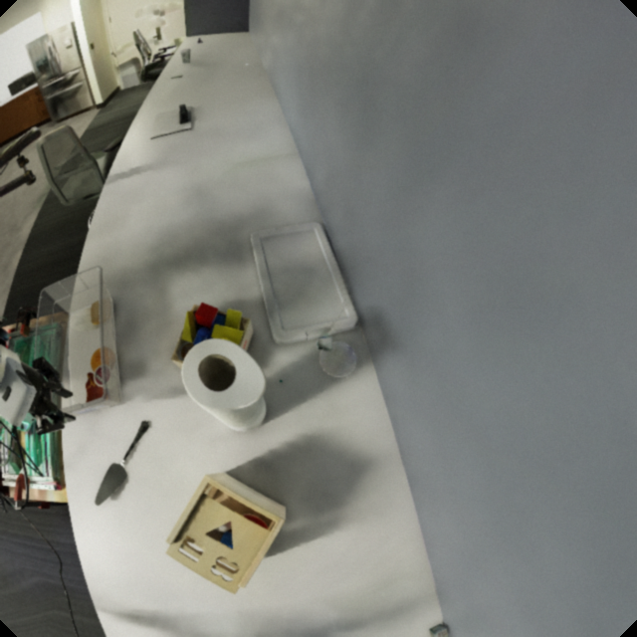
Q1. How far is the white paper towel roll at pixel (234, 390) located from the cake server at pixel (114, 469), in cm? No need to be exact. Don't use digits.
A1. forty-three centimetres

Q2. I'm about to grab the clear plastic box lid. How wide is it, in cm? No need to be exact. Don't use digits.
A2. twenty centimetres

Q3. From where this photo was taken, how far away is the cake server, in cm? No need to be exact. Don't use digits.
A3. forty-eight centimetres

